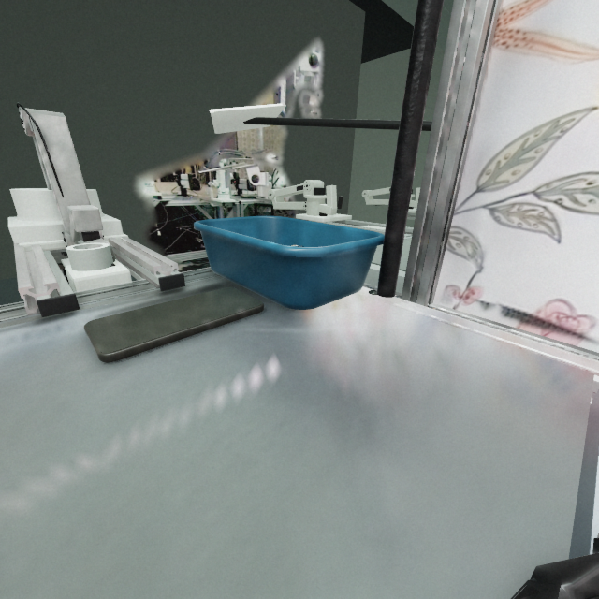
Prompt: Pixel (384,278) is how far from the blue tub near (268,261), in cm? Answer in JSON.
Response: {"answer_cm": 13.7}

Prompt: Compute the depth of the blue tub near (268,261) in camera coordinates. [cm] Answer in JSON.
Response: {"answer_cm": 29.6}

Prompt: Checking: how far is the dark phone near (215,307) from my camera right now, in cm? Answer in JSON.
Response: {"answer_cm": 28.8}

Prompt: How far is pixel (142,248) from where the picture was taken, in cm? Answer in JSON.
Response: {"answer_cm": 43.7}

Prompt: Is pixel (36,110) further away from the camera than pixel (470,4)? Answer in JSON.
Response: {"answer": true}

